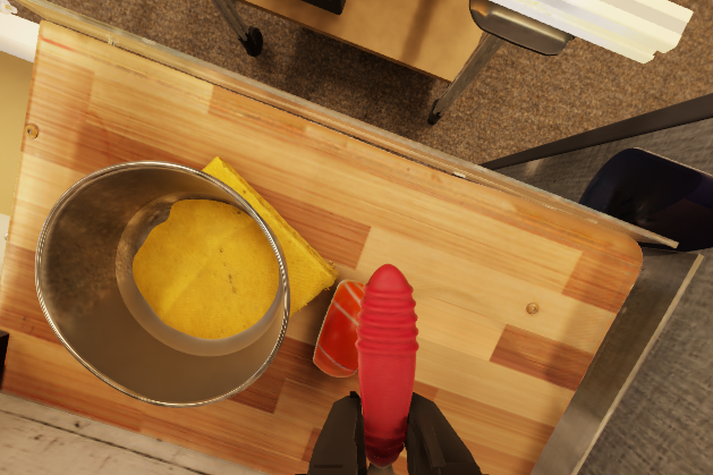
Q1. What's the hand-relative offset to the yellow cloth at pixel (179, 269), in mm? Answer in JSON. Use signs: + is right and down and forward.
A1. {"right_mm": -120, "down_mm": -56, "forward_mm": 60}

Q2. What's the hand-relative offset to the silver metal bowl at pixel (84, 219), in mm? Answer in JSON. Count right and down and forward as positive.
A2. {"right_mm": -145, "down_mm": -86, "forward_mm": 28}

